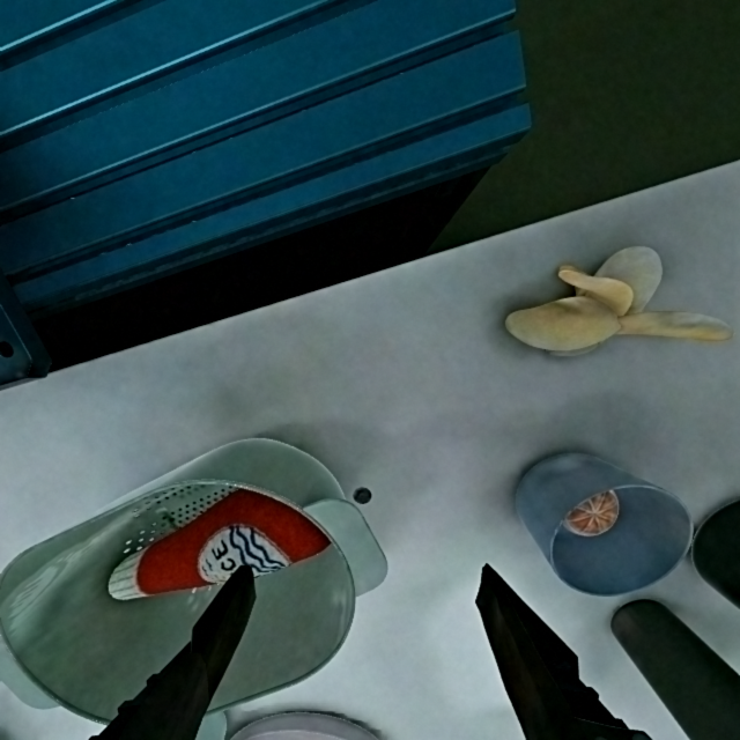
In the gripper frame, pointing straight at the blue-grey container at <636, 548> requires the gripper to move down.
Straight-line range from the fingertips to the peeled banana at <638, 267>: 255 millimetres.
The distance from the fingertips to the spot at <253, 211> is 251 millimetres.
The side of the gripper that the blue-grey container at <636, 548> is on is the right.
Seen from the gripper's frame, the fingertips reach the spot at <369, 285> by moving 2 millimetres right, 135 millimetres up and 128 millimetres forward.
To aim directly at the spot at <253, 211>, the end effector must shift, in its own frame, up.
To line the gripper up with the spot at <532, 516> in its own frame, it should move 151 millimetres right and 72 millimetres down.
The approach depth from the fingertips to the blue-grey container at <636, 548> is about 92 millimetres.
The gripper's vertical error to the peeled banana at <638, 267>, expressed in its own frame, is 140 millimetres up.
